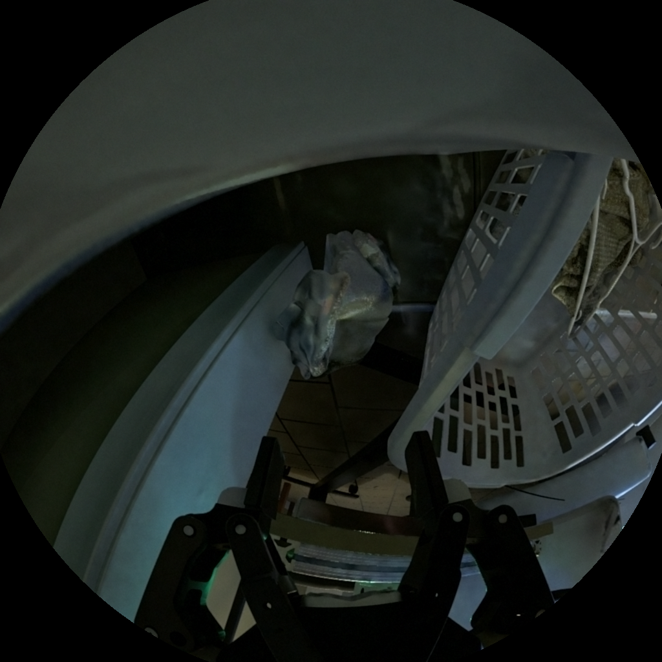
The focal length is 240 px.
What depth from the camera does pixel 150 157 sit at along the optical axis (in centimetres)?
3.2

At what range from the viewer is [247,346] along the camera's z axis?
23.1 centimetres

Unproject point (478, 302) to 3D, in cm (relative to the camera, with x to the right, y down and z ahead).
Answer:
(8.9, -1.7, 12.7)

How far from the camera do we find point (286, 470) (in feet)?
3.654

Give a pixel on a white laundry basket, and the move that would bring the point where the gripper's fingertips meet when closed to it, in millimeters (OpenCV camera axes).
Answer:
(508, 324), offset (95, -55, 7)

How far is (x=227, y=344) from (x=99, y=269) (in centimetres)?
50.2

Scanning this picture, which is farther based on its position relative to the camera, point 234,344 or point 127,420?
point 234,344

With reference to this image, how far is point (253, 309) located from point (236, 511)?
0.203 meters

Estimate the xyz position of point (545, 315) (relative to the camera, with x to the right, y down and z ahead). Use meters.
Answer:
(0.420, -0.031, 0.343)

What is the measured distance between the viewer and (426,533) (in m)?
0.069

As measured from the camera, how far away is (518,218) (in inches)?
3.76

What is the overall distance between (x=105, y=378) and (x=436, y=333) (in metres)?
0.526

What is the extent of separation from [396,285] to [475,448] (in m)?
0.292

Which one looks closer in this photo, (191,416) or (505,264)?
(505,264)

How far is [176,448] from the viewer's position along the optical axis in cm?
13.5

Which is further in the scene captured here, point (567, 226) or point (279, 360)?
point (279, 360)

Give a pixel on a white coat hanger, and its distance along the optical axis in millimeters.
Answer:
[571, 323], 270 millimeters

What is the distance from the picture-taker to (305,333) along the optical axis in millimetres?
238

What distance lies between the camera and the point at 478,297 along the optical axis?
0.420ft
